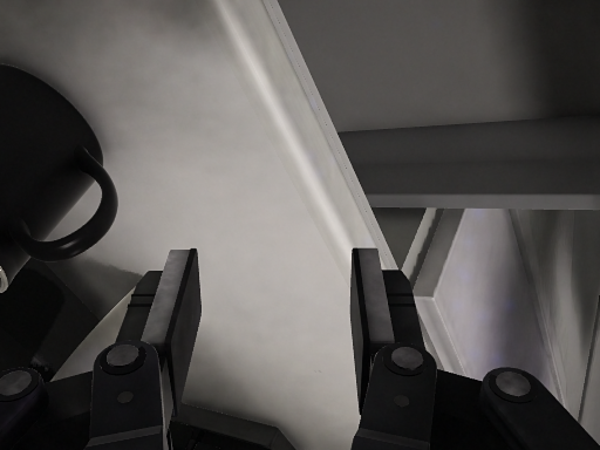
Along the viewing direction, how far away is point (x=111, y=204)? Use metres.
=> Around 0.309 metres.
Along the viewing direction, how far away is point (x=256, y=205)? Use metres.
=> Around 0.335 metres.
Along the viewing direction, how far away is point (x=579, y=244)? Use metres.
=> Around 0.912 metres.
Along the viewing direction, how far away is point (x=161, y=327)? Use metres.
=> Around 0.130 metres.
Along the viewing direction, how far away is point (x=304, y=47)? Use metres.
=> Around 0.495 metres.
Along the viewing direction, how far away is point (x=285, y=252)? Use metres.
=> Around 0.358 metres.
